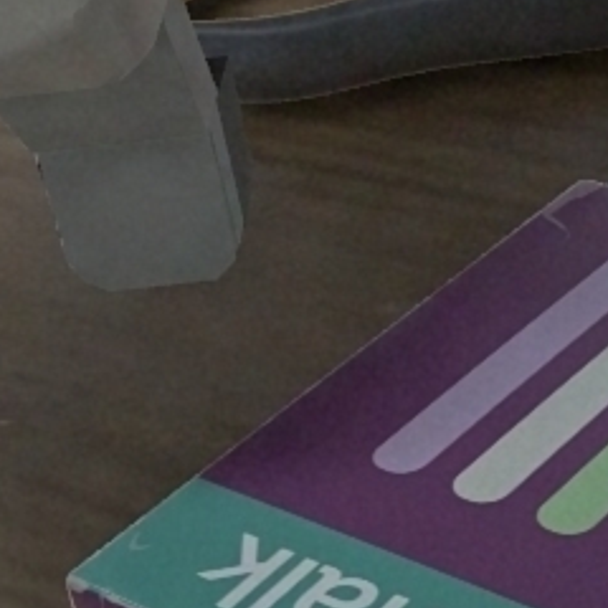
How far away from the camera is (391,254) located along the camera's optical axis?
0.339 meters

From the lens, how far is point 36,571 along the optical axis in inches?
11.88

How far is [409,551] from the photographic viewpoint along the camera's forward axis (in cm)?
23.6

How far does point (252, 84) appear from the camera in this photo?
369 mm

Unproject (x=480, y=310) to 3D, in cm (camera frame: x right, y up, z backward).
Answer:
(1.6, -0.1, -26.4)

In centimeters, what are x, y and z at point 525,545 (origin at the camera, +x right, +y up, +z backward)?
(1.8, -1.9, -23.4)

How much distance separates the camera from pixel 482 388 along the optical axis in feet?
0.832

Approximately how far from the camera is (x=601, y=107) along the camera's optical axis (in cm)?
35.8

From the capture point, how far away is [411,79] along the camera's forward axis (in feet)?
1.224

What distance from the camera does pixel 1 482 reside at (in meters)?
0.316

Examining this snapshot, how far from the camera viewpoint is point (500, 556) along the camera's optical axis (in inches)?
9.20

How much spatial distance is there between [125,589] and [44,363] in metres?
0.098

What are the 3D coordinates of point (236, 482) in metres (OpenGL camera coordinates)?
(-0.006, -0.015, -0.248)
